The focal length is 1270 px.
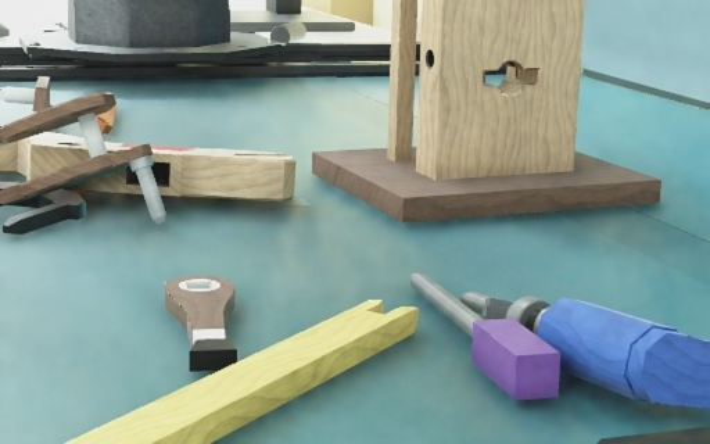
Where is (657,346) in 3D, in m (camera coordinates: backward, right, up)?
(-0.356, 0.085, -0.035)

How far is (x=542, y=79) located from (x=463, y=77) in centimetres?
4.5

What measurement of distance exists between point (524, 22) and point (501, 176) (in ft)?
0.252

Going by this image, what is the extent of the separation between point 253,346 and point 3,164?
11.44 inches

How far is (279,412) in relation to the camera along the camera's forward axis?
367mm

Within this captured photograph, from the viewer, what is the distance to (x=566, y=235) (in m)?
0.578

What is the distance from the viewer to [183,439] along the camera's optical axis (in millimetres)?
332

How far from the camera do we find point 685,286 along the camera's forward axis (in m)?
0.503

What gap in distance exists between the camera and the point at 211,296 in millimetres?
449

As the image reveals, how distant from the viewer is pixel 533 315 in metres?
0.415

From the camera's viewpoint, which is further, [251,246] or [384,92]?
[384,92]

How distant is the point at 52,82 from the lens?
99.7 centimetres

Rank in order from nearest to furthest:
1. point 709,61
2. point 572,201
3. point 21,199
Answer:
1. point 21,199
2. point 572,201
3. point 709,61

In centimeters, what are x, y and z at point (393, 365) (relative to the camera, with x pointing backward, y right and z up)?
(-40.7, 1.2, -4.6)

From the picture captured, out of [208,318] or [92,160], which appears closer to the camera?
[208,318]

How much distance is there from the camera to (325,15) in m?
1.599

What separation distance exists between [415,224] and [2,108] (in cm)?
40.6

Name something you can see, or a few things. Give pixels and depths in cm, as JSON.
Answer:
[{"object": "foreleg", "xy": [189, 296], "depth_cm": 44.8}, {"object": "hind legs", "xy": [88, 121], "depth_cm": 58.1}, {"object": "pole", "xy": [330, 344], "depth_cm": 39.7}, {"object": "horse", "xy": [180, 161], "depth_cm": 60.1}]
